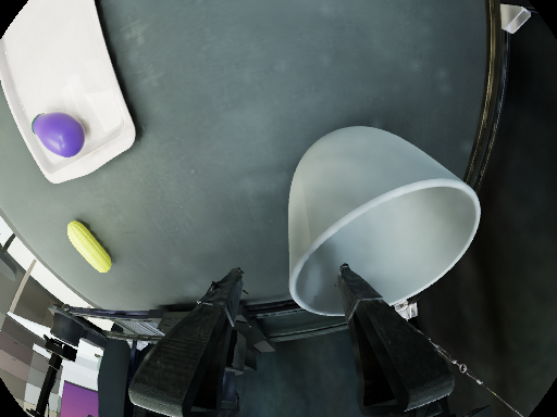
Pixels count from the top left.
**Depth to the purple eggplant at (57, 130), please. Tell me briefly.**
The distance from the camera to the purple eggplant at (57, 130) is 10.6cm.

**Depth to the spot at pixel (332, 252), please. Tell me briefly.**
The distance from the camera to the spot at pixel (332, 252) is 18.9cm.

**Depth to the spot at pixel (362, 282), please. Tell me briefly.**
The distance from the camera to the spot at pixel (362, 282) is 9.7cm.

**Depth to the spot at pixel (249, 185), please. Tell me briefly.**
The distance from the camera to the spot at pixel (249, 185) is 20.1cm.

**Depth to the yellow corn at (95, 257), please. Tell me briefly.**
The distance from the camera to the yellow corn at (95, 257) is 21.7cm.

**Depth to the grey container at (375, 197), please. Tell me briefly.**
The distance from the camera to the grey container at (375, 197) is 7.9cm.

